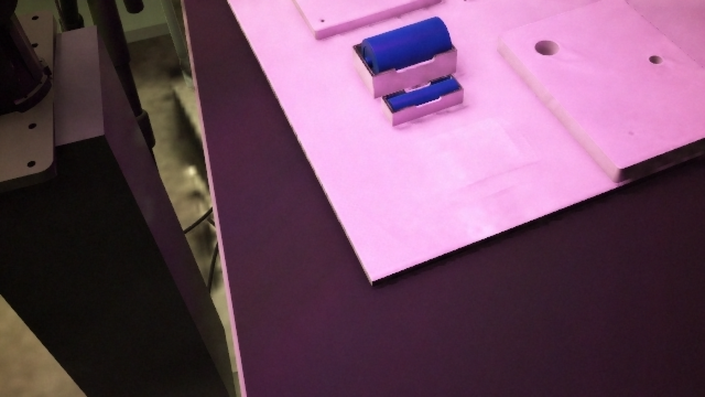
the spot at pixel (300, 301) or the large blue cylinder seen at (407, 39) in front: spot at pixel (300, 301)
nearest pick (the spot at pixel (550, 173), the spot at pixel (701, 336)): spot at pixel (701, 336)
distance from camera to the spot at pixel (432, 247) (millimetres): 419
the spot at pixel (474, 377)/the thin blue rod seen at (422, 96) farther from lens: thin blue rod seen at (422, 96)
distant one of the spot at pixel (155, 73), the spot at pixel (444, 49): spot at pixel (155, 73)
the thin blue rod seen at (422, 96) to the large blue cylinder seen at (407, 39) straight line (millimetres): 44
